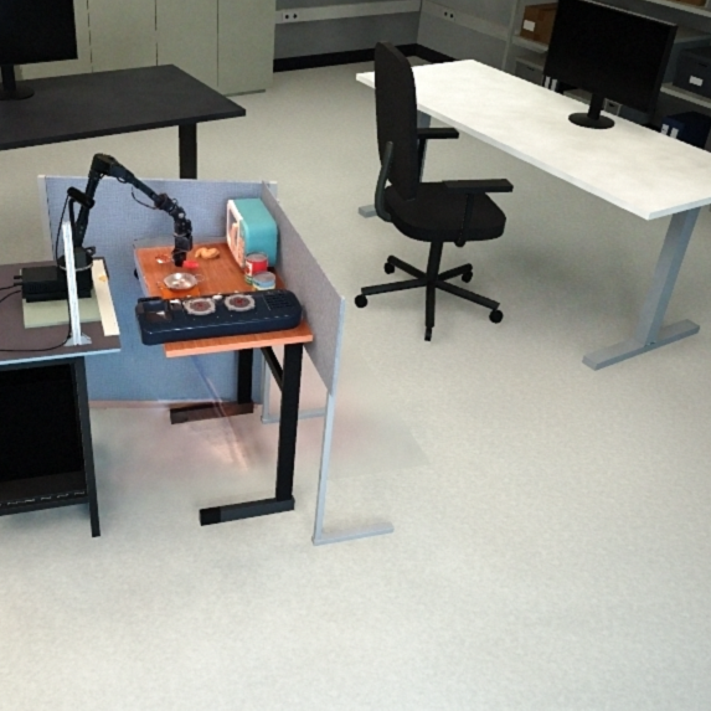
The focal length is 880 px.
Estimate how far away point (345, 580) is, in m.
2.557
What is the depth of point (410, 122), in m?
3.197
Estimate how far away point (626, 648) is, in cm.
240.4
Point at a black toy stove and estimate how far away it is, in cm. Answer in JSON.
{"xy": [222, 314], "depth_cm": 237.4}
